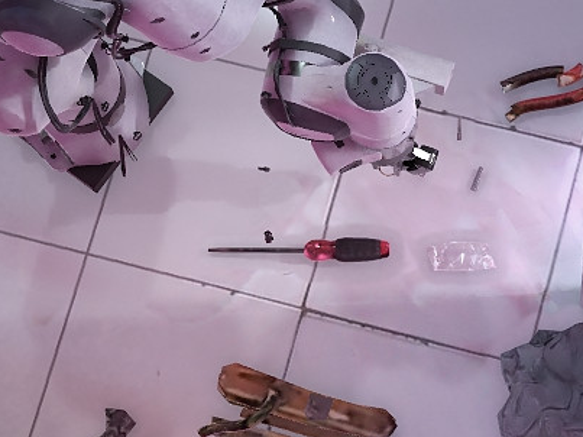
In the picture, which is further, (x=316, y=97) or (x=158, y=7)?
(x=316, y=97)

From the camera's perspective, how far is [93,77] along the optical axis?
2.873 metres

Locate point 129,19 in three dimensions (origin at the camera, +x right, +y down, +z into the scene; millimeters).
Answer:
(-171, -210, 2472)

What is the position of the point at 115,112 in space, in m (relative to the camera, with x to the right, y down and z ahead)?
(-0.225, -0.136, 2.987)

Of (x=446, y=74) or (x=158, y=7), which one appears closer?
(x=158, y=7)

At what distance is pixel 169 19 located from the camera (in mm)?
2464

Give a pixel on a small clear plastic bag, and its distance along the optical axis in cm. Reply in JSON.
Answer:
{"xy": [465, 253], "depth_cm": 303.6}

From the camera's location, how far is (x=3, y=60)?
2.745m

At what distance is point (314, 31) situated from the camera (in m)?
2.708

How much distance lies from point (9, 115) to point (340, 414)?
1.934 feet

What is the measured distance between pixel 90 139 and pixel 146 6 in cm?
60.3

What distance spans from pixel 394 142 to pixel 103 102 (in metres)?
0.400

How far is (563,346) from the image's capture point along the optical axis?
2.962 m

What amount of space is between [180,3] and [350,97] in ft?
0.932

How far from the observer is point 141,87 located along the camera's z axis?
121.83 inches

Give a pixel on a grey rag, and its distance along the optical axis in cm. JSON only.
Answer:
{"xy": [580, 379], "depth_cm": 295.4}

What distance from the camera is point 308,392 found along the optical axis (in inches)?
117.55

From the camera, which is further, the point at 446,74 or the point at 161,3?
the point at 446,74

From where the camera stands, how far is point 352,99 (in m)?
2.653
